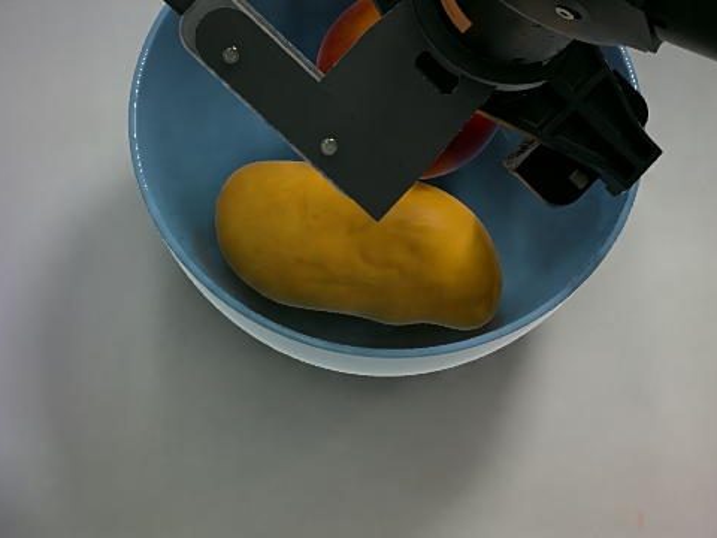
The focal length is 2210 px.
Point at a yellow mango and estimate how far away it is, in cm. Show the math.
Location: (290, 251)
Opposite edges: (215, 220), (501, 270)
Apparent size = √((501 - 215)² + (270 - 220)²) = 290 px
Actual size ≈ 11.6 cm
Distance = focal length × actual size / apparent size = 2210 × 11.6 / 290 = 88.4 cm
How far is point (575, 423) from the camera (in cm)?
91.0
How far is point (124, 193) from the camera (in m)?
0.938
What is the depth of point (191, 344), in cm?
91.2
